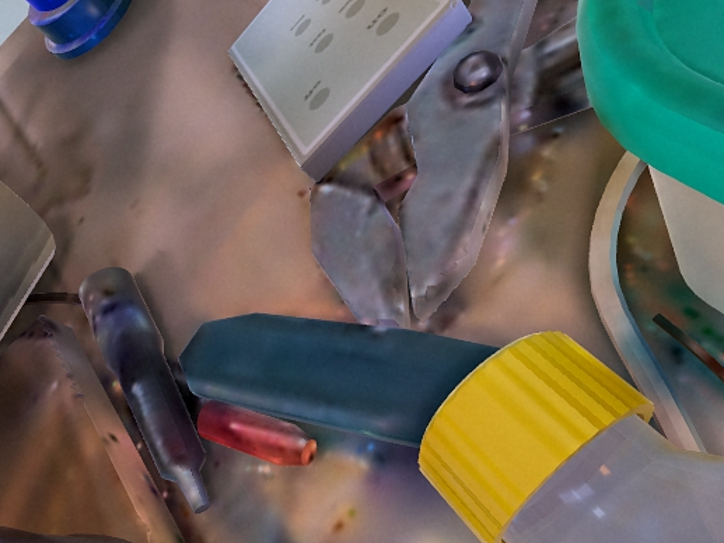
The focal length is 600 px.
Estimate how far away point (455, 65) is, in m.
0.144
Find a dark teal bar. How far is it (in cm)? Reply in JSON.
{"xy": [279, 354], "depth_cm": 14.2}
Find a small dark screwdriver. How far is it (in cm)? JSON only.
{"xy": [146, 372], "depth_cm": 15.8}
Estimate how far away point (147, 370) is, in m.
0.158
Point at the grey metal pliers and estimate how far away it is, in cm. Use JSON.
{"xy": [356, 249], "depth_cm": 14.6}
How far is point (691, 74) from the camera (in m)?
0.062
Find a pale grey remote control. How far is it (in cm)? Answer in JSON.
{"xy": [321, 63], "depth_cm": 16.4}
